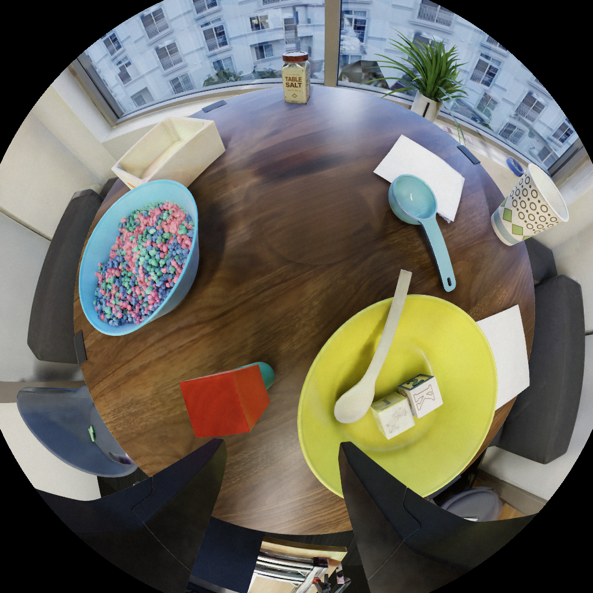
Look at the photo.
Tell me how far into the scene the white block at pixel [391, 410] sits, measured from the camera. A rough figure will do. Write numbers in words.
sixteen centimetres
Tell me how far into the scene the spot at [399, 346] sits, measured from the camera. A rough figure will do. Write numbers in words.
twenty centimetres
Tell me how far into the scene the blue bowl at pixel [102, 240] sits, measured from the camera. A rough figure will do. Write numbers in words.
twenty centimetres
